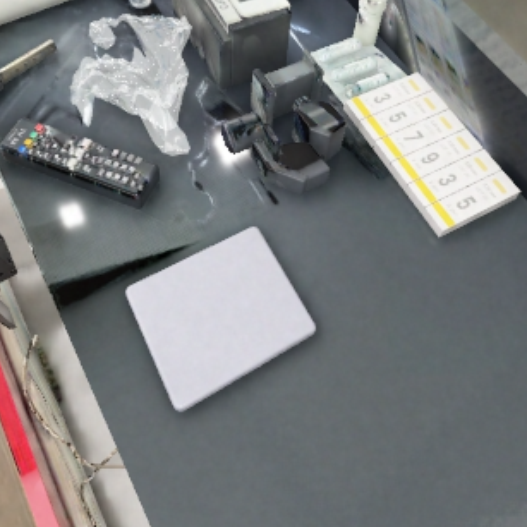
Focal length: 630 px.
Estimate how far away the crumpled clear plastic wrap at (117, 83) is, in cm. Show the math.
Real span ≈ 11.7 cm
Edges: (72, 83), (186, 85)
Apparent span = √((186 - 72)² + (85 - 83)²) = 114 px
Distance = focal length · real span / apparent span = 630 · 11.7 / 114 = 64.7 cm
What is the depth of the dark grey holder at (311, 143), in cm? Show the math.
Real span ≈ 12.4 cm
Edges: (261, 175), (322, 70)
Apparent span = √((322 - 261)² + (175 - 70)²) = 121 px
Distance = focal length · real span / apparent span = 630 · 12.4 / 121 = 64.6 cm
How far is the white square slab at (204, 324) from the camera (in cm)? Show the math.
Real span ≈ 13.6 cm
Edges: (150, 351), (289, 282)
Apparent span = √((289 - 150)² + (351 - 282)²) = 155 px
Distance = focal length · real span / apparent span = 630 · 13.6 / 155 = 55.3 cm
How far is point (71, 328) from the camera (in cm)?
53.8
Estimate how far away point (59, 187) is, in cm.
60.9
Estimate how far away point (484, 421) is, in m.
0.51
